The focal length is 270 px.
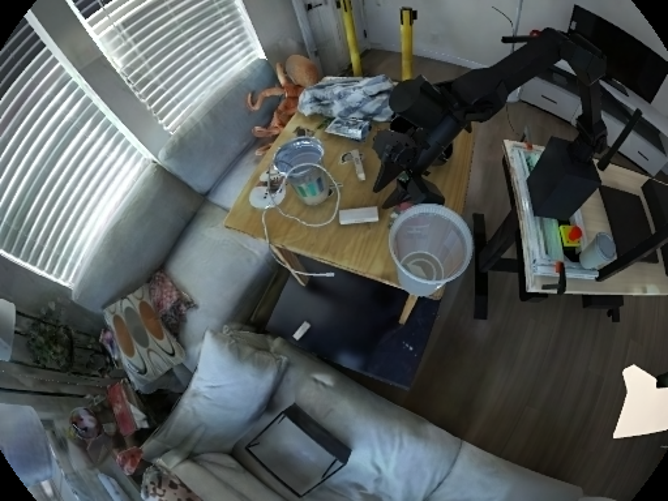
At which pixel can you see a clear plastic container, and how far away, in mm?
(428, 232), 417 mm

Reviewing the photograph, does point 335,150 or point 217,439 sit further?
point 217,439

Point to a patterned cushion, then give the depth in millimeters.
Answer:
(138, 354), 880 millimeters

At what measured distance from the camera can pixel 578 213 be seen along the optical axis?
641 millimetres

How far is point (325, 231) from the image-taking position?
1.747 ft

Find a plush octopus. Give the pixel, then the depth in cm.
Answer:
[304,67], 125.0 cm

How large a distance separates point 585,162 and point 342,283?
93.5 centimetres

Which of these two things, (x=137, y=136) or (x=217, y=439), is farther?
(x=137, y=136)

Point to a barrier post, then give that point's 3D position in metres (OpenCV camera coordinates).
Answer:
(407, 38), at (0.392, -1.127, 1.074)

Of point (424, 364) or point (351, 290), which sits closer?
point (351, 290)

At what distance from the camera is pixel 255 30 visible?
128.5cm

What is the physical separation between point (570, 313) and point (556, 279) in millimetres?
904

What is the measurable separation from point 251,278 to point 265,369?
0.39 metres

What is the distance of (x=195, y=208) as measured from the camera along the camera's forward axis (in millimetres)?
1302

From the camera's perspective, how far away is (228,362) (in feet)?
2.76

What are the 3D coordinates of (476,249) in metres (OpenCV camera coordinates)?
(0.761, -0.003, 1.290)

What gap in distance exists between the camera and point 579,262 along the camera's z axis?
0.58 m

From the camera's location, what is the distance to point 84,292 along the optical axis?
0.88 meters

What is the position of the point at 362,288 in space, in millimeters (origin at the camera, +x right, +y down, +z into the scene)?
(108, 149, 1024)

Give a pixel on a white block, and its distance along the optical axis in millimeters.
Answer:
[363, 214], 516 millimeters

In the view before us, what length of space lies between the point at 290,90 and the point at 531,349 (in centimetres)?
191.6

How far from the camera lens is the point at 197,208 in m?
1.32
